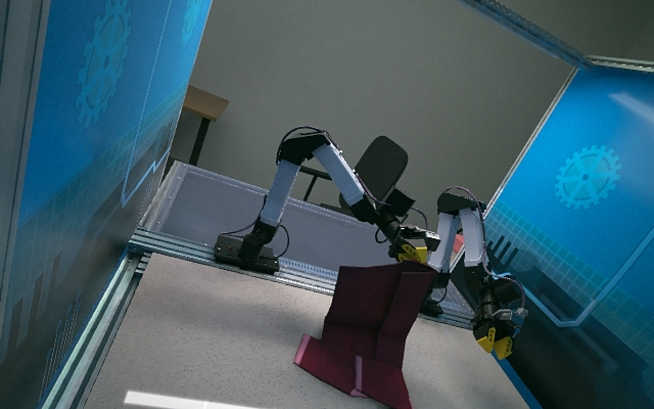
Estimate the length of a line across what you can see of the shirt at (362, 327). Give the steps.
True span: about 29.8 cm
Edges: (351, 396), (374, 265)
Apparent span = sqrt((374 - 351)^2 + (396 - 265)^2) = 133 px
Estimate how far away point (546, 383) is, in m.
1.168
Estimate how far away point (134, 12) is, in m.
0.456
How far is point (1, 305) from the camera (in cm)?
26.8
